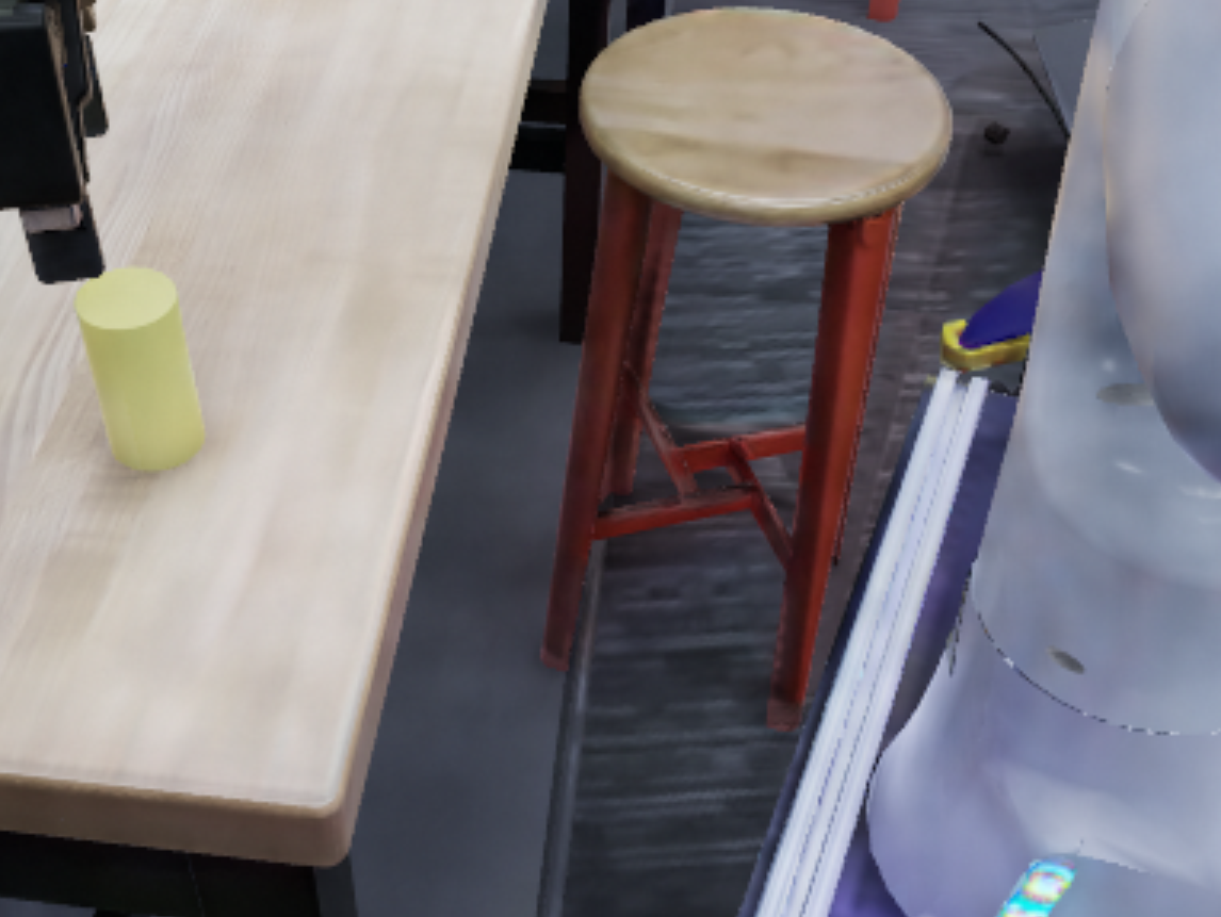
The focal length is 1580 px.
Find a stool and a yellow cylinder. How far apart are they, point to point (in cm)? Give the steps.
Stool: pixel (739, 71), depth ~ 144.9 cm
Yellow cylinder: pixel (148, 333), depth ~ 59.1 cm
Gap across the image ~ 47.4 cm
Depth gap = 144.9 - 59.1 = 85.8 cm
Distance = sqrt(gap across the image**2 + depth gap**2) = sqrt(47.4**2 + 85.8**2) = 98.0 cm
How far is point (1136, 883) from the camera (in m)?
0.53
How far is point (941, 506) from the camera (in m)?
0.75
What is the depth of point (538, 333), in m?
2.27
